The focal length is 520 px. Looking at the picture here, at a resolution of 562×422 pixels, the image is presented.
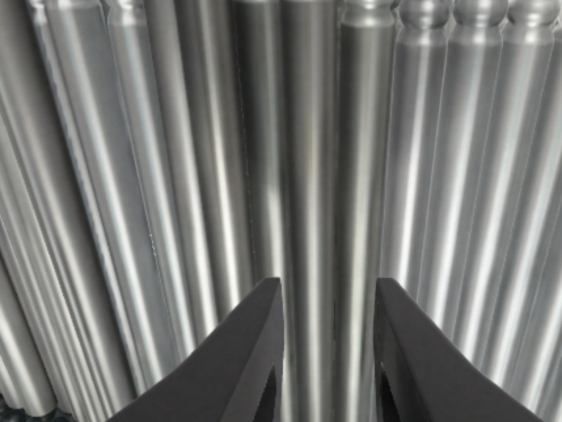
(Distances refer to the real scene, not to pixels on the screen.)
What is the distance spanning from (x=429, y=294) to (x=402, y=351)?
0.061 m

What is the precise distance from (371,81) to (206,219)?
0.140 ft

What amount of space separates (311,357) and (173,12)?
78 millimetres

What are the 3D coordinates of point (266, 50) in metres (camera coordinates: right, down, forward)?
(-0.002, -0.027, 0.090)

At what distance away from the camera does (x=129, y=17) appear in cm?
9.8

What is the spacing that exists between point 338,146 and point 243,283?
0.037m

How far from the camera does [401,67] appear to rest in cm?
9.4

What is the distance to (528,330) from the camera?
0.407 ft

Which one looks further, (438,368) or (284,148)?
(284,148)

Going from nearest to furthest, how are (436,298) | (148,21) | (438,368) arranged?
(438,368) → (148,21) → (436,298)

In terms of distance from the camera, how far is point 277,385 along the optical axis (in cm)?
8.2

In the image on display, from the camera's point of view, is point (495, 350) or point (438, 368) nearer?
point (438, 368)

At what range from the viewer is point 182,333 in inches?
5.45

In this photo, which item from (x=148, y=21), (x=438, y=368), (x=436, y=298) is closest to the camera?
(x=438, y=368)

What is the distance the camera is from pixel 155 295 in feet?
0.433

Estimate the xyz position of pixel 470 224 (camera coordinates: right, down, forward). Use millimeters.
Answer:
(40, 3, 108)

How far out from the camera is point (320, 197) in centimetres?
10.0

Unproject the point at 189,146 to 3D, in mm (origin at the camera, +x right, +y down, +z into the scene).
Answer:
(-18, -13, 105)

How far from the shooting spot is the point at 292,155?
9.7 cm

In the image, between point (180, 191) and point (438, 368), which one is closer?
point (438, 368)

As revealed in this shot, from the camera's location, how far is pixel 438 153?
0.101 metres

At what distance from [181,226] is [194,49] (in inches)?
1.60
